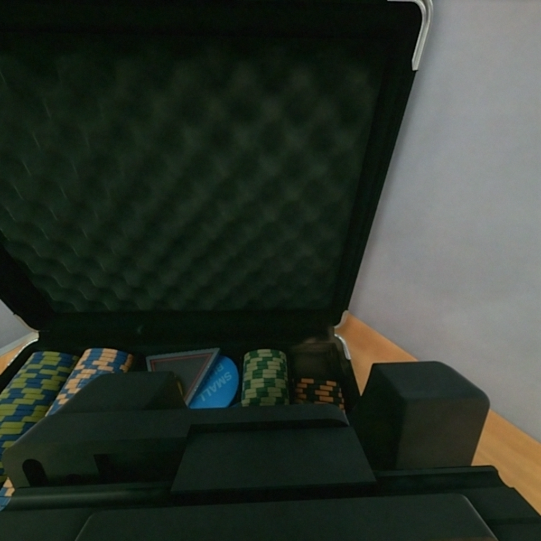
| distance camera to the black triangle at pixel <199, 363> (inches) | 6.7 |
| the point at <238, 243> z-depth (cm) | 15.6 |
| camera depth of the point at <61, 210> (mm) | 137 |
